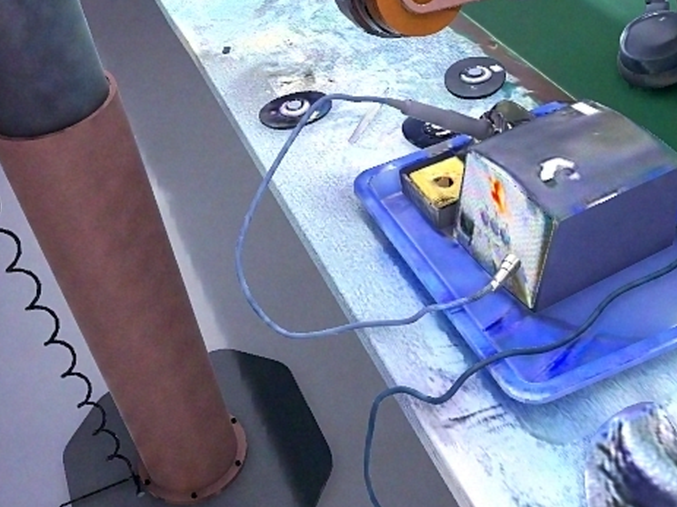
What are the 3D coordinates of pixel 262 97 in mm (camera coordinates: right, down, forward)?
(-104, -213, 1157)

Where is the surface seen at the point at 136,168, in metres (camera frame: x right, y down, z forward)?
(-0.271, -0.114, 1.129)

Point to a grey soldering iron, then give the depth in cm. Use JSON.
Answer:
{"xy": [442, 119], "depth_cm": 84.9}

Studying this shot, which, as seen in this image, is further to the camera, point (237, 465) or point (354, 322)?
point (237, 465)

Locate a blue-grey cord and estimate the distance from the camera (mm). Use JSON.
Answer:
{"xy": [320, 101], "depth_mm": 804}

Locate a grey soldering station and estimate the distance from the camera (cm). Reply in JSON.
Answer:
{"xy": [532, 199], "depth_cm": 75.9}

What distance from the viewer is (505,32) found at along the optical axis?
1.201 m

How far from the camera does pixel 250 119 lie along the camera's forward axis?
1.120 meters

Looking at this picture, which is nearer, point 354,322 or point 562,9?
point 354,322

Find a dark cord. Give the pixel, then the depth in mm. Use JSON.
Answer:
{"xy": [477, 368], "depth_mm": 723}

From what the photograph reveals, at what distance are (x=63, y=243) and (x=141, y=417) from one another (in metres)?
0.386

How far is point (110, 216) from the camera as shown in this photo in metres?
1.110

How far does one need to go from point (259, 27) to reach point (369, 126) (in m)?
0.345

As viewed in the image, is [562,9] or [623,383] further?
[562,9]

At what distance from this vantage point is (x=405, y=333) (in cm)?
80.8

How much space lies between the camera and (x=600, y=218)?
2.506 ft

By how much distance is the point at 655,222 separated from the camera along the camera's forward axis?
80.9 centimetres

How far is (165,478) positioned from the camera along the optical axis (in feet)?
4.935

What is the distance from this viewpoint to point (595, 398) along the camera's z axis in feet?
2.394

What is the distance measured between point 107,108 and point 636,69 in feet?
2.110

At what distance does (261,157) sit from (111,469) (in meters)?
0.833
